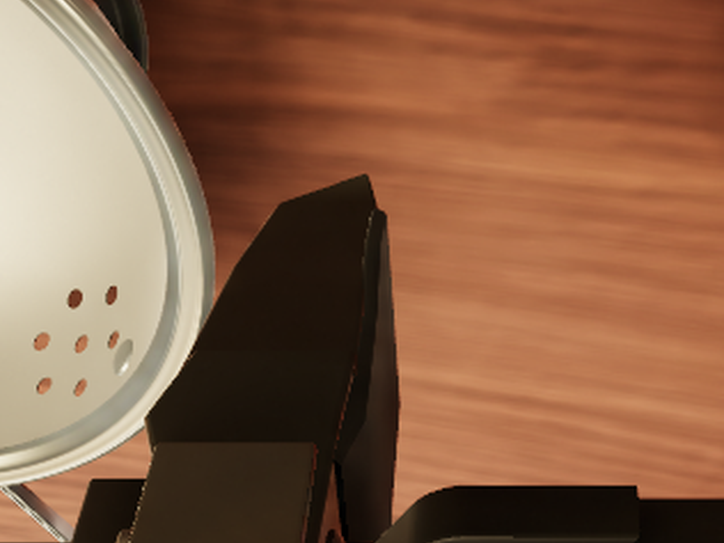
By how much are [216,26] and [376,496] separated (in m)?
0.10

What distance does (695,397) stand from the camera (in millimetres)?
234

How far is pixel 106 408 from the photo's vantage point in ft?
0.66

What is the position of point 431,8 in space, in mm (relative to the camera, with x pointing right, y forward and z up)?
(9, 201, 33)

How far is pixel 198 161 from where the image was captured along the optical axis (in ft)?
0.74

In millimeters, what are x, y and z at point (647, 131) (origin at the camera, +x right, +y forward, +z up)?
(36, 206, 18)

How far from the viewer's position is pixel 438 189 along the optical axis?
0.22 meters

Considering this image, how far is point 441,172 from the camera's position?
21.8 cm

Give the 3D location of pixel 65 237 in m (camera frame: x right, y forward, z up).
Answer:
(-0.038, 0.217, 0.005)

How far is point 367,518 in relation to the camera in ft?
0.42

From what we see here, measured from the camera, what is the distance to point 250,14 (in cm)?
20.8

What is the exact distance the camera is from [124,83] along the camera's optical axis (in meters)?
0.17

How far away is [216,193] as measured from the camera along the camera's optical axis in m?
0.23
